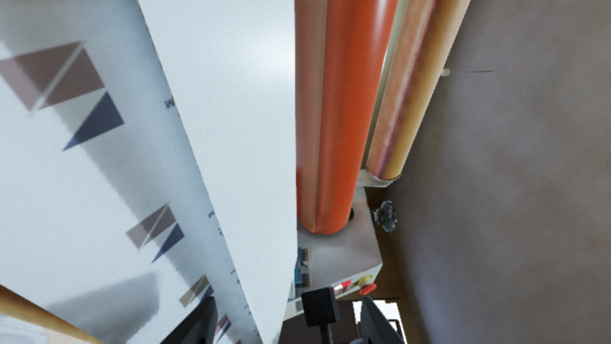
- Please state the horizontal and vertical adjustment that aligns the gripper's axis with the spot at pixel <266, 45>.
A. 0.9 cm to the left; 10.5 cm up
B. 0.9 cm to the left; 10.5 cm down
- A
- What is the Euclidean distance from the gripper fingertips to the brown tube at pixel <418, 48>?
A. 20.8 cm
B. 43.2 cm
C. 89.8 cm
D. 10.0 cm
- B
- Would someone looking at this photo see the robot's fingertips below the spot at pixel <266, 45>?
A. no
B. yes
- B
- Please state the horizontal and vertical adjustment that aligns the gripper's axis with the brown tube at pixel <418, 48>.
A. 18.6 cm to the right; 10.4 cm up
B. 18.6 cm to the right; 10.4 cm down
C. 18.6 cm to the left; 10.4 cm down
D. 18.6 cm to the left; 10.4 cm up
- A
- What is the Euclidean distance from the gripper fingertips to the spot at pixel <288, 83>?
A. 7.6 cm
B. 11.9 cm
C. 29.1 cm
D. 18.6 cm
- B
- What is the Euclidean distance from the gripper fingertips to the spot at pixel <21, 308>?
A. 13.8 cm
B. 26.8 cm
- A
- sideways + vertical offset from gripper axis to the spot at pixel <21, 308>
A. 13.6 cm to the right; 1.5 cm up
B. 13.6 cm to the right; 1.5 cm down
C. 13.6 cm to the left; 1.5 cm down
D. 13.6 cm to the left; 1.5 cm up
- C
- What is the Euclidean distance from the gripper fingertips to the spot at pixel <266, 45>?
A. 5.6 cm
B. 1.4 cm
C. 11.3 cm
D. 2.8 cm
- C
